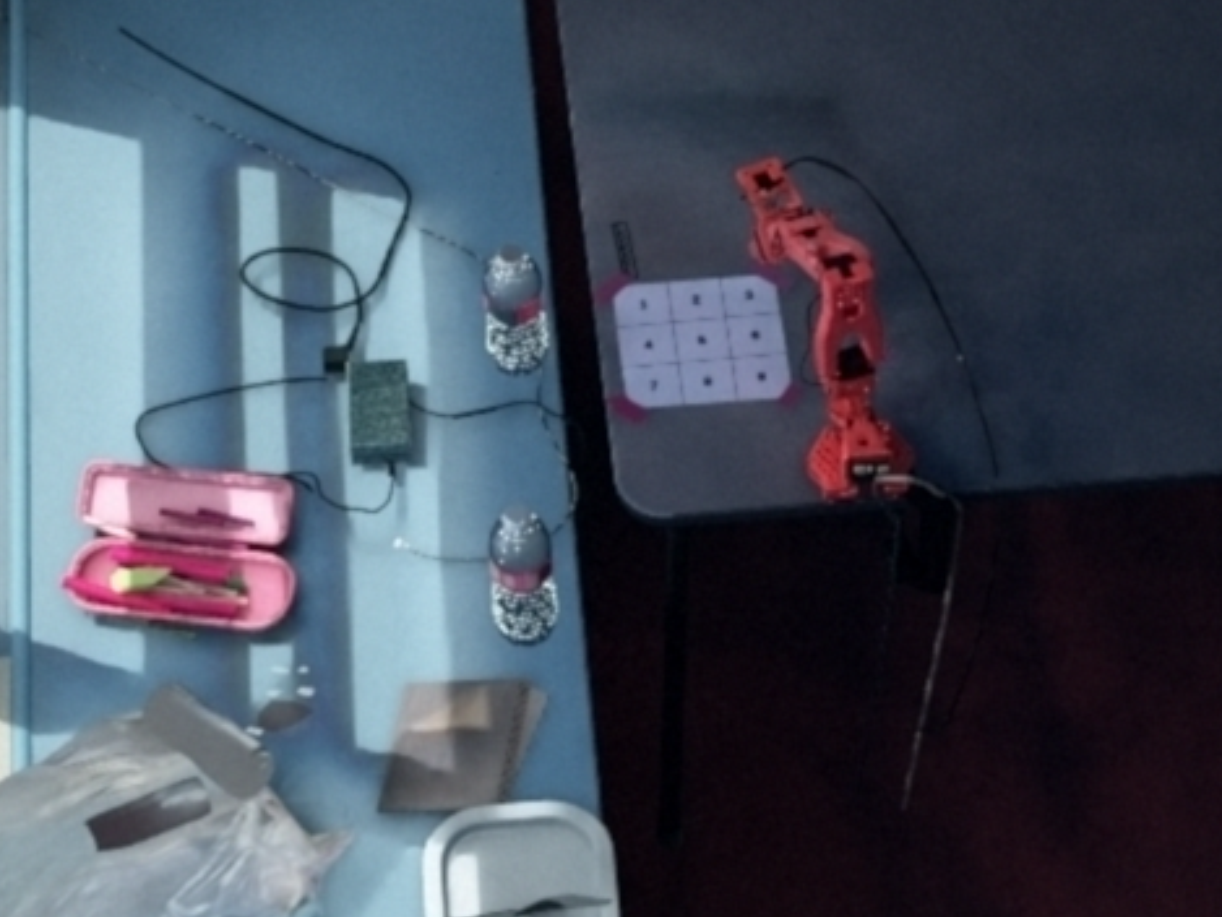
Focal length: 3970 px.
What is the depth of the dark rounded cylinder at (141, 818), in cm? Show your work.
Physical span ≈ 12.3 cm
Opposite edges: (93, 838), (208, 792)
Span in the image = √((208 − 93)² + (838 − 792)²) = 124 px
Depth = focal length × physical span / span in the image = 3970 × 12.3 / 124 = 393.8 cm
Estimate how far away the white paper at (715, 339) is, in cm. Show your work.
Physical span ≈ 18.2 cm
Opposite edges: (620, 349), (783, 333)
Span in the image = √((783 − 620)² + (349 − 333)²) = 164 px
Depth = focal length × physical span / span in the image = 3970 × 18.2 / 164 = 440.6 cm
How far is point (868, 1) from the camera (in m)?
4.729
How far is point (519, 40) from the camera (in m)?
4.783
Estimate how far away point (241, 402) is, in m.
4.439
